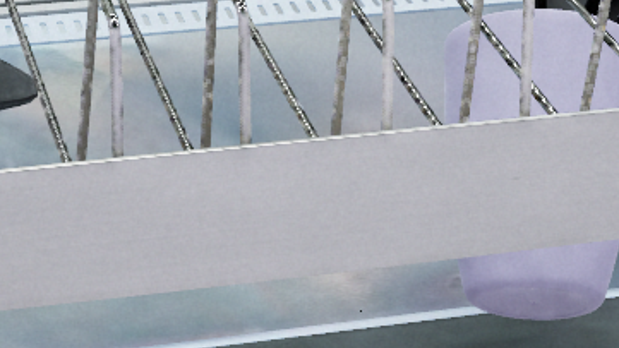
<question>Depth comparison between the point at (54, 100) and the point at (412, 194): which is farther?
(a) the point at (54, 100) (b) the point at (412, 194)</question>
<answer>a</answer>
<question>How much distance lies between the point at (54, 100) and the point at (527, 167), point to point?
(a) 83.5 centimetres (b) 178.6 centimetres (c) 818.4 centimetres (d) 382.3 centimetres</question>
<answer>a</answer>
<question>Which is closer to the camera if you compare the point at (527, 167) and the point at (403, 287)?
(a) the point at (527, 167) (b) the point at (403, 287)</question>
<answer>a</answer>
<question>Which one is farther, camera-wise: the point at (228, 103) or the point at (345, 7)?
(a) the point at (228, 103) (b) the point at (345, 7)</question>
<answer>a</answer>
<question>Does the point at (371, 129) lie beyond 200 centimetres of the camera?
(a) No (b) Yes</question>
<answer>a</answer>
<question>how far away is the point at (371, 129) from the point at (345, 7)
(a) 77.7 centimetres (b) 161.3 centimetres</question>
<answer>a</answer>
